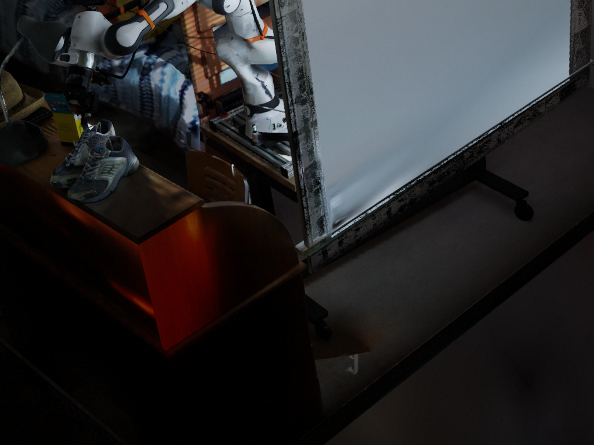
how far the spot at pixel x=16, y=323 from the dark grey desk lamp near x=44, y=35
144 cm
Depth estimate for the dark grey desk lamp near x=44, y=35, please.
313 cm
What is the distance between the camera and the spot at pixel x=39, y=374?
403 cm
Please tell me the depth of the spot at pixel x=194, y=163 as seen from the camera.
400 cm
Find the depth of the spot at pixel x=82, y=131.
330 cm
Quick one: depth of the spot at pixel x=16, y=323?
418 cm
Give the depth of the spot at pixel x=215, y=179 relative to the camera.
394 cm
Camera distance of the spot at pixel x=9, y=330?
429 cm
